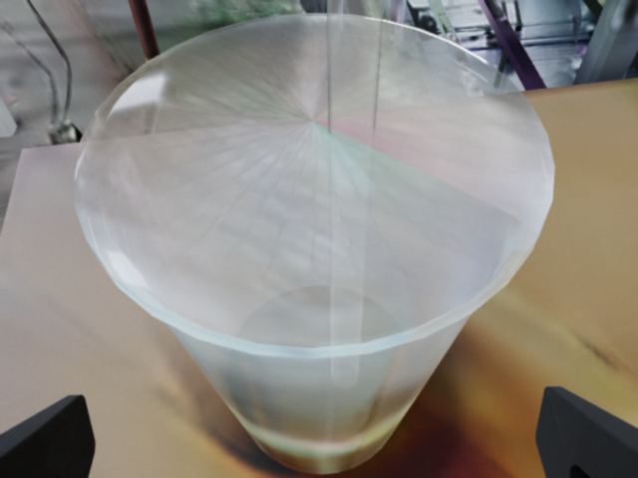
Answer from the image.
Question: What distance is the clear plastic drink cup at [261, 220] from the camera at? Measure in cm. A rough figure will do. Reply in plain English.
Answer: The camera is 10 cm from the clear plastic drink cup at [261, 220].

Question: Estimate depth: pixel [51, 470]. Measure in cm. A rough figure will do. Reply in plain English.
Answer: Somewhere near 9 cm.

Question: Depth estimate for pixel [591, 449], please. Measure in cm. A rough figure will do. Reply in plain English.
Answer: Close to 9 cm.

